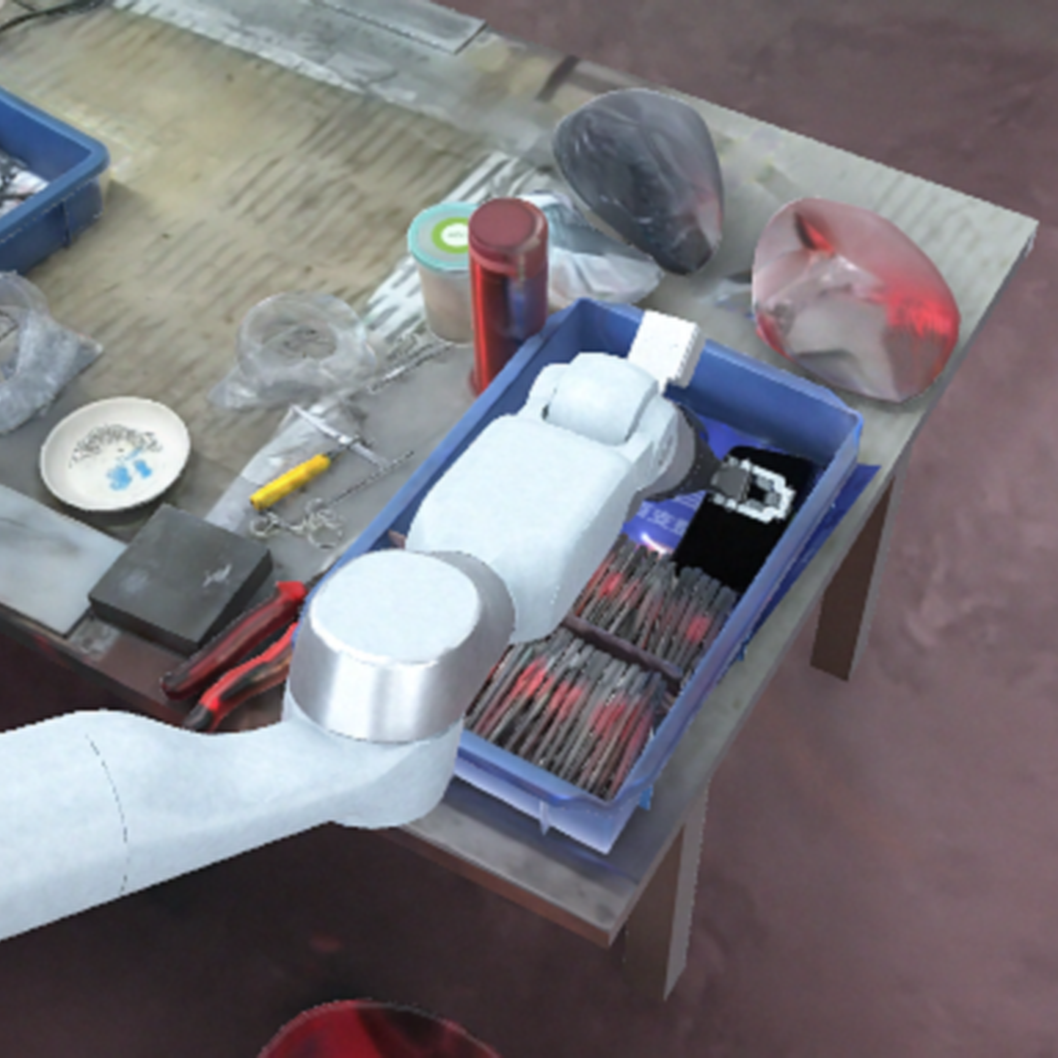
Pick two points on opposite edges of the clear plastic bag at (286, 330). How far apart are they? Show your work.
True size ~ 9.3 cm
Edge pixels: (282, 292), (294, 399)
Size in pixels = sqrt((294 - 282)**2 + (399 - 292)**2) = 108 px
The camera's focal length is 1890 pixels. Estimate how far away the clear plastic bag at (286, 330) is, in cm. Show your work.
Distance from the camera = focal length * true size / size in pixels = 1890 * 9.3 / 108 = 162.8 cm
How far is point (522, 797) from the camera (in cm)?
136.5
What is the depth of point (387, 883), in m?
2.05
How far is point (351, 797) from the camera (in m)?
0.92
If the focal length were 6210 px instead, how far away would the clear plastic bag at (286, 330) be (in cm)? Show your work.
Distance from the camera = focal length * true size / size in pixels = 6210 * 9.3 / 108 = 534.8 cm
